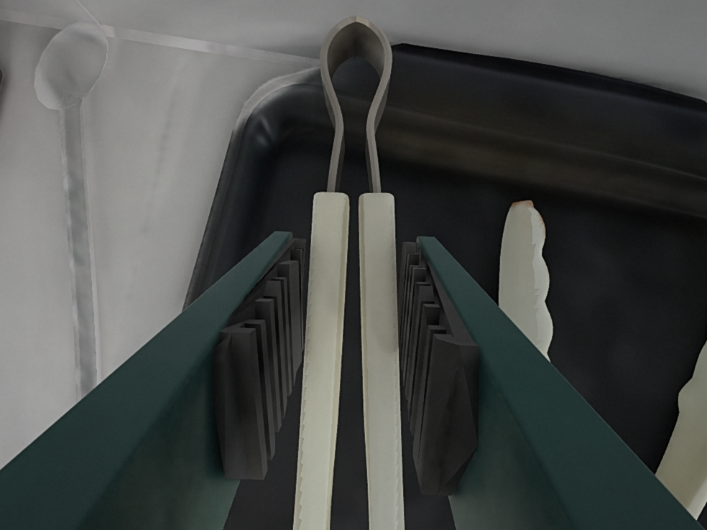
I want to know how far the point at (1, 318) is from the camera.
~0.173 metres.
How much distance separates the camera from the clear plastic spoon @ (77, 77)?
~0.177 metres.
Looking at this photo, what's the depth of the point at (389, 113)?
~0.161 metres.
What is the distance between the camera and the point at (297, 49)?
~0.177 metres.
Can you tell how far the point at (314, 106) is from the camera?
~0.168 metres.
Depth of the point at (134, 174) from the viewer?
~0.180 metres.
